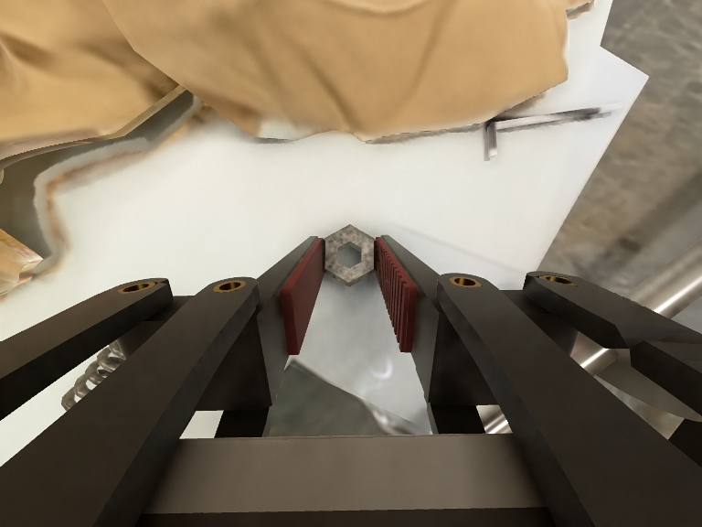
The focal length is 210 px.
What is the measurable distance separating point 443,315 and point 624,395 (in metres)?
0.18

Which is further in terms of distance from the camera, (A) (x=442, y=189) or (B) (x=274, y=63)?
(A) (x=442, y=189)

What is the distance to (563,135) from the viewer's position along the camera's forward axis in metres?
0.14

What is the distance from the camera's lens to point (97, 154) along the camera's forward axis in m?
0.14

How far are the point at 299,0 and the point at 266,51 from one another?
0.072ft

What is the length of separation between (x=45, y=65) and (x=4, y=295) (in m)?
0.14

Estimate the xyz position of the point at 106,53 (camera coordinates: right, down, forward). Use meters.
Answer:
(-0.125, -0.108, 0.109)

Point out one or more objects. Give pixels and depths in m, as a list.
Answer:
- allen key (496, 124): 0.131 m
- metal hex nut (349, 275): 0.113 m

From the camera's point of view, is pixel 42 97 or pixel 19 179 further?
pixel 19 179

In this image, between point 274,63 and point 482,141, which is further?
point 482,141

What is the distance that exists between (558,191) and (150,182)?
0.26 m

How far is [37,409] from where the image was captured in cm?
12.3

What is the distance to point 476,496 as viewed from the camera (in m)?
0.02

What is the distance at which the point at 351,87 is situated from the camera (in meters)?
0.12

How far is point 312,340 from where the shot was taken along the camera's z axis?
0.413 ft

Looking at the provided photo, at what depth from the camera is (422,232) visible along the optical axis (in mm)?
132

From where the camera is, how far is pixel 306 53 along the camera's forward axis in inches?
3.77

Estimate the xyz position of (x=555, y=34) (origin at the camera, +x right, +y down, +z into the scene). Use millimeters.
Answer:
(114, -128, 118)
